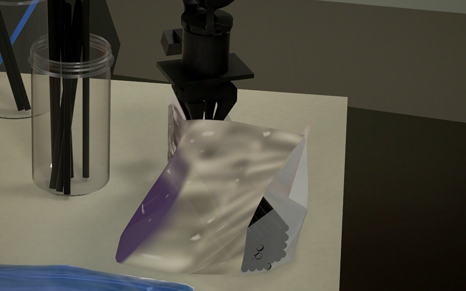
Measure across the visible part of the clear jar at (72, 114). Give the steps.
Physical size ≈ 9.5 cm
Edge pixels: (31, 115), (110, 114)
Apparent size = √((110 − 31)² + (115 − 114)²) = 79 px
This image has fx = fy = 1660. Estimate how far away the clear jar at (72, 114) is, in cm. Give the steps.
Distance from the camera = focal length × physical size / apparent size = 1660 × 9.5 / 79 = 199.6 cm
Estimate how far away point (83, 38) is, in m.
2.02
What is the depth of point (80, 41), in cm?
201.7
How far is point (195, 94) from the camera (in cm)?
198.1
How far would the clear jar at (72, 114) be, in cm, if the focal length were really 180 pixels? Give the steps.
Distance from the camera = focal length × physical size / apparent size = 180 × 9.5 / 79 = 21.6 cm
